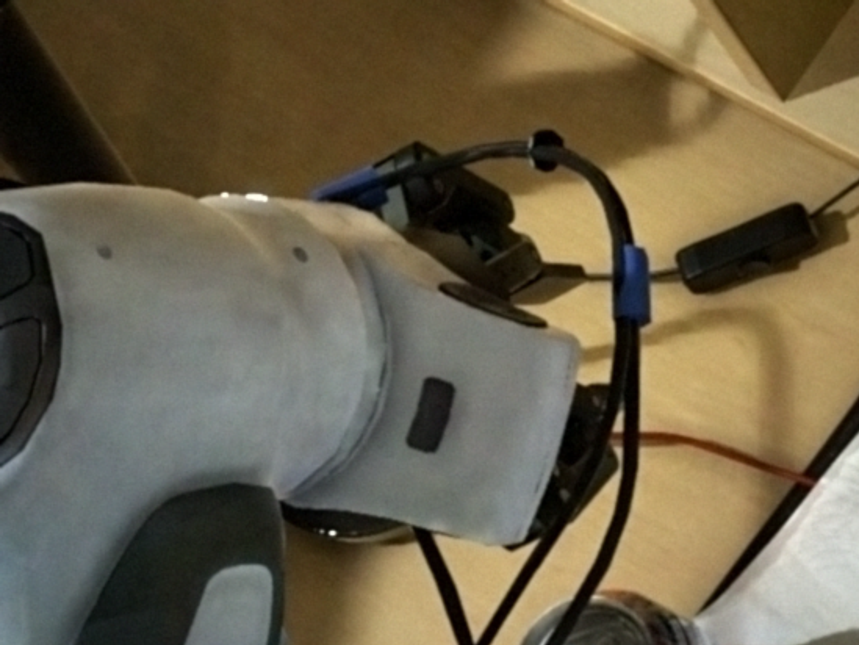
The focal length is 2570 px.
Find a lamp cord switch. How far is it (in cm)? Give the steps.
Position in the image: (775, 232)
Edges: (680, 277), (813, 222)
Apparent span = √((813 - 680)² + (277 - 222)²) = 144 px
True span ≈ 5.9 cm
Depth = focal length · true span / apparent span = 2570 · 5.9 / 144 = 105.3 cm
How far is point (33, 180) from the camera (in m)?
1.05
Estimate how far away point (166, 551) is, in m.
0.65
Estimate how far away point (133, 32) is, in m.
1.24
